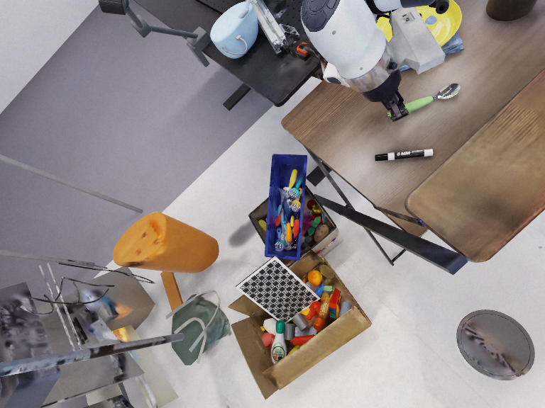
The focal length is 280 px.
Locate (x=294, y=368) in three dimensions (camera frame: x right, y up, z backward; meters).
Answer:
(0.078, -0.593, -0.990)

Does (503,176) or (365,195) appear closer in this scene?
(503,176)

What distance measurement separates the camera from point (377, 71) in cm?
45.3

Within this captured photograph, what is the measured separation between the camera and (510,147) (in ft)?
1.391

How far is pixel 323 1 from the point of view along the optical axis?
0.367 meters

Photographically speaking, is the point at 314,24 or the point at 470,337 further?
the point at 470,337

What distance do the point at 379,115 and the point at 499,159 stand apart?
0.949ft

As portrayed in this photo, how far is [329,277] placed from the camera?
1.107 meters

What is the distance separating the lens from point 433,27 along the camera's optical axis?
648 millimetres

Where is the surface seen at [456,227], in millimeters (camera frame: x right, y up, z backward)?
(278, -35, -417)

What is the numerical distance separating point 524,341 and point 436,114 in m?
0.924

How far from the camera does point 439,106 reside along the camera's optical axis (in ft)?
2.013

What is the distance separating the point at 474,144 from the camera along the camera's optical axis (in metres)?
0.443

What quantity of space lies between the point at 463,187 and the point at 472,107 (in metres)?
0.274

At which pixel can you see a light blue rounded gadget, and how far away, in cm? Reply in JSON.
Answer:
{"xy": [243, 18], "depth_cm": 74.5}

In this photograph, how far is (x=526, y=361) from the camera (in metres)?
0.946

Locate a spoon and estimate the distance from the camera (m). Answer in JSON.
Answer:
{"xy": [446, 93], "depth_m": 0.610}

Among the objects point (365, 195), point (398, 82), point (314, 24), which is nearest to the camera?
point (314, 24)

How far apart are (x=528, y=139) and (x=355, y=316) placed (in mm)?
734
